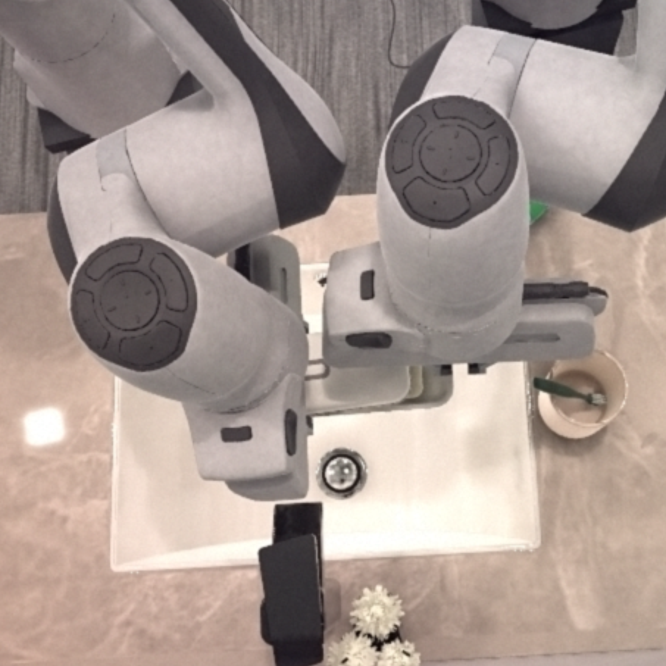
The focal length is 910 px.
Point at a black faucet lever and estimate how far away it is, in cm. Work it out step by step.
Position in the image: (300, 612)
Endpoints: (266, 608), (320, 600)
Apparent span = sqrt((320 - 266)^2 + (608 - 600)^2) = 55 px
Actual span ≈ 4.6 cm
Distance = focal length * actual span / apparent span = 910 * 4.6 / 55 = 76.1 cm
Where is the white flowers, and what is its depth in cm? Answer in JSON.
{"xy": [391, 663], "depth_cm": 77.7}
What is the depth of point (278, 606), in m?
0.759
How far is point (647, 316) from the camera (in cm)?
97.7
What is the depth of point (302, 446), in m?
0.683
